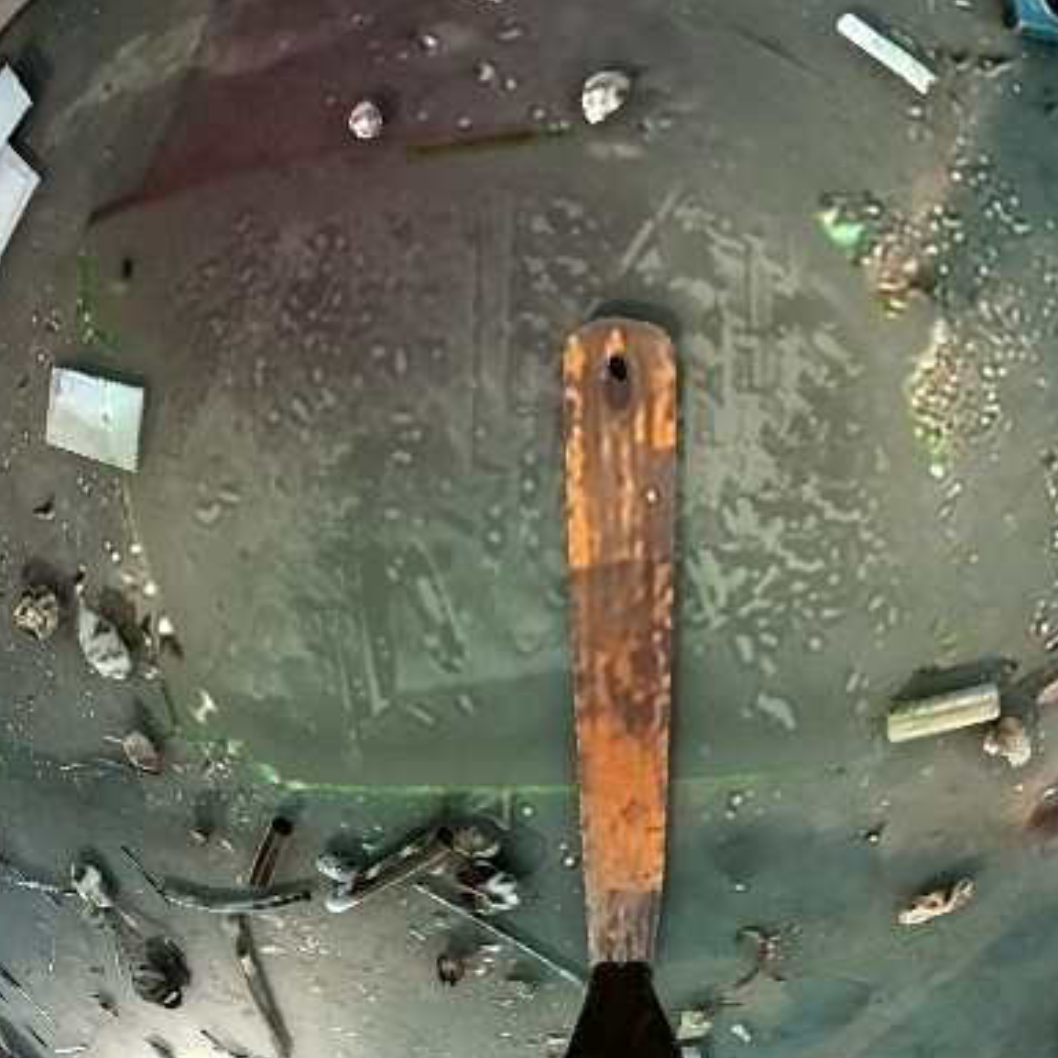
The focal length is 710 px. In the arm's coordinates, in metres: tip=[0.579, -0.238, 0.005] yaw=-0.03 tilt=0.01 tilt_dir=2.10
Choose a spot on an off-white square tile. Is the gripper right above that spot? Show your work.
Off-white square tile: at (94, 413)
Going straight down, the gripper lands at: (625, 766)
Gap right in the image ≈ -0.129 m
Gap up in the image ≈ 0.087 m
Image right, in the arm's axes = (cos(yaw), sin(yaw)) = (cos(-0.03), sin(-0.03)) = (1.000, -0.030)
Image up, in the arm's axes = (-sin(yaw), cos(yaw)) = (0.030, 1.000)
Move = gap right * image right + gap up * image up = -0.129 * (1.000, -0.030) + 0.087 * (0.030, 1.000) = (-0.126, 0.091) m
Goal = tip + move = (0.579, -0.238) + (-0.126, 0.091) = (0.453, -0.147) m
Length of the move = sqrt((-0.126)^2 + 0.091^2) = 0.155 m
Lined up (within 0.02 m)? 0.155 >= 0.02, so no
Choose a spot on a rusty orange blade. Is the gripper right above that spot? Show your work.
Rusty orange blade: at (616, 575)
Going straight down, the gripper lands at: (625, 766)
Gap right in the image ≈ -0.001 m
Gap up in the image ≈ 0.047 m
Image right, in the arm's axes = (cos(yaw), sin(yaw)) = (cos(-0.03), sin(-0.03)) = (1.000, -0.030)
Image up, in the arm's axes = (-sin(yaw), cos(yaw)) = (0.030, 1.000)
Move = gap right * image right + gap up * image up = -0.001 * (1.000, -0.030) + 0.047 * (0.030, 1.000) = (0.000, 0.047) m
Goal = tip + move = (0.579, -0.238) + (0.000, 0.047) = (0.579, -0.191) m
Length of the move = sqrt(0.000^2 + 0.047^2) = 0.047 m
Lined up (within 0.02 m)? 0.047 >= 0.02, so no
